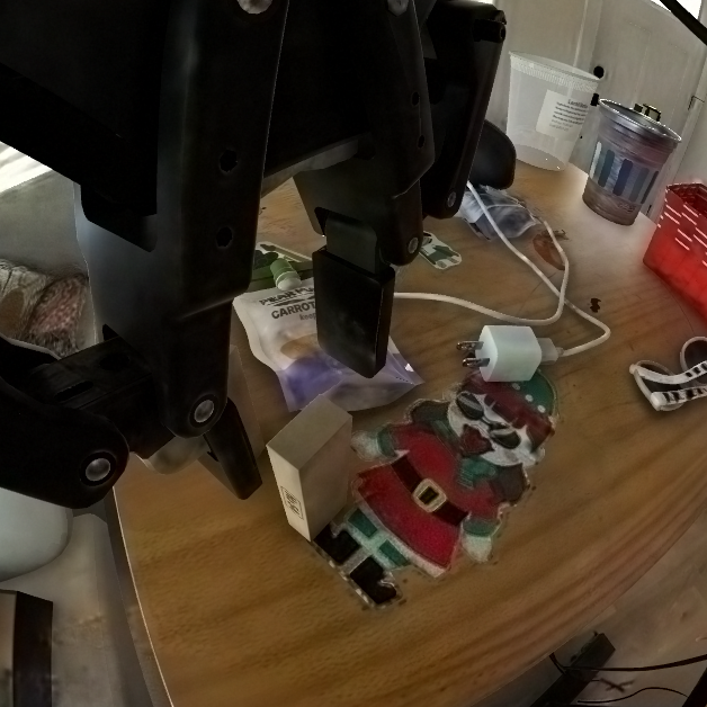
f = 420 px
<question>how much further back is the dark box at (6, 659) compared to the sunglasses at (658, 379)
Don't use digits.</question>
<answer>Sixteen centimetres</answer>
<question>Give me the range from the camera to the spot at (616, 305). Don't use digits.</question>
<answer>Thirty centimetres</answer>
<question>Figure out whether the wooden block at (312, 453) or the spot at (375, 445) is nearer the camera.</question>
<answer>The wooden block at (312, 453)</answer>
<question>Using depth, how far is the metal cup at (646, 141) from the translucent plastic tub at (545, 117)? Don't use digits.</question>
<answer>Fourteen centimetres</answer>
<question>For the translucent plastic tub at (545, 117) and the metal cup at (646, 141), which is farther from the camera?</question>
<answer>The translucent plastic tub</answer>
